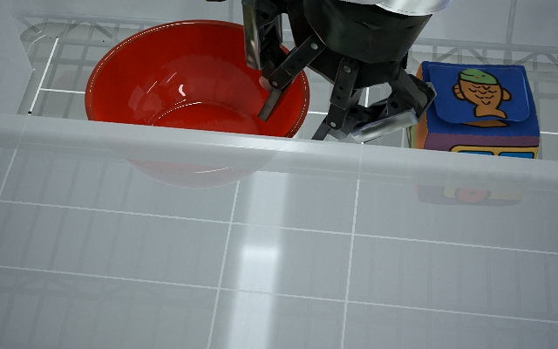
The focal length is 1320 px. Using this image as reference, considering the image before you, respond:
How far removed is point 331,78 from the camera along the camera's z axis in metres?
0.856

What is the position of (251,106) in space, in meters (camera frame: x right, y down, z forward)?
(-0.021, -0.052, 0.996)

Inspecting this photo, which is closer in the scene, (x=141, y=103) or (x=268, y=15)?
(x=268, y=15)

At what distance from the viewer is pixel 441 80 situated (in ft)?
2.978

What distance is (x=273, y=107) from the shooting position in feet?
2.960

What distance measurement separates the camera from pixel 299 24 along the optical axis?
2.750ft

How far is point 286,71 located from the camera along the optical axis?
86.2 centimetres

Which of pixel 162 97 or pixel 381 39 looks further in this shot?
pixel 162 97

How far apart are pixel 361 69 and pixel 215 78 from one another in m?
0.199

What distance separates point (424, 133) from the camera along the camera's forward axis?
0.886m

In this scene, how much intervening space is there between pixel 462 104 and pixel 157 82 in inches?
9.56

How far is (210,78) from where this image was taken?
1.007 meters

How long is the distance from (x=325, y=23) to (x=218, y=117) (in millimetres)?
223

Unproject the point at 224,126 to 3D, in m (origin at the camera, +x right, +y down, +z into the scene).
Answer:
(-0.041, -0.036, 0.990)

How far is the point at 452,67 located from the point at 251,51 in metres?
0.150

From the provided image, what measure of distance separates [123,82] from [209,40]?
0.241 ft

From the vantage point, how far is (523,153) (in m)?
0.890

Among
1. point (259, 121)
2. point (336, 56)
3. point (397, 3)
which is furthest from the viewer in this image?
point (259, 121)

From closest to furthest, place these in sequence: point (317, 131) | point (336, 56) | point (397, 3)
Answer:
point (397, 3) → point (336, 56) → point (317, 131)

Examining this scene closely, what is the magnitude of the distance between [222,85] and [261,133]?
0.053 m

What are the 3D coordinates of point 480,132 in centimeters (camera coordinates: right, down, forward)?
(13.5, -2.8, 88.0)

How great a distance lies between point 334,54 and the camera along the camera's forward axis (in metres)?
0.839

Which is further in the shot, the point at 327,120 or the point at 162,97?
the point at 162,97
